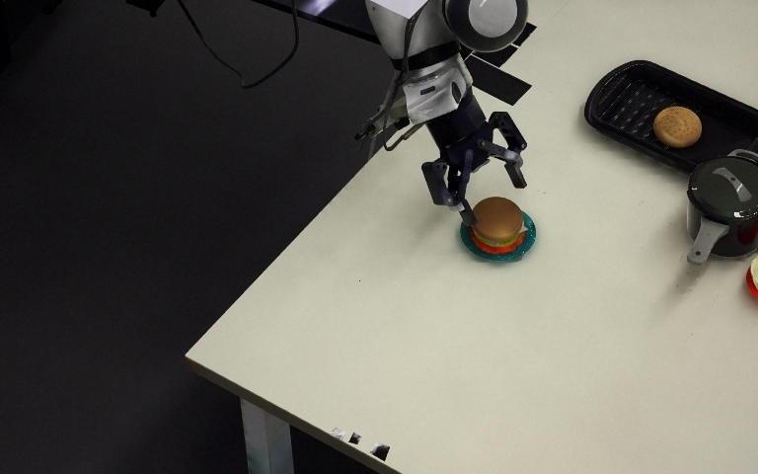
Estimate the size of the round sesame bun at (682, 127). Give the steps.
Real size ≈ 6.6 cm
Endpoints: (653, 127), (701, 127)
Size in the image = 701 - 653 = 48 px
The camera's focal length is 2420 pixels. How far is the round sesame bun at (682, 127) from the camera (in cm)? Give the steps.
Distance = focal length × real size / size in the image = 2420 × 6.6 / 48 = 332.8 cm
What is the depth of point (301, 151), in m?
4.411
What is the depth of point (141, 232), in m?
4.286
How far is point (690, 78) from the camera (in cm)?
341.4
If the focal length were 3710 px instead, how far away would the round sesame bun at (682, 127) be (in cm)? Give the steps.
Distance = focal length × real size / size in the image = 3710 × 6.6 / 48 = 510.1 cm
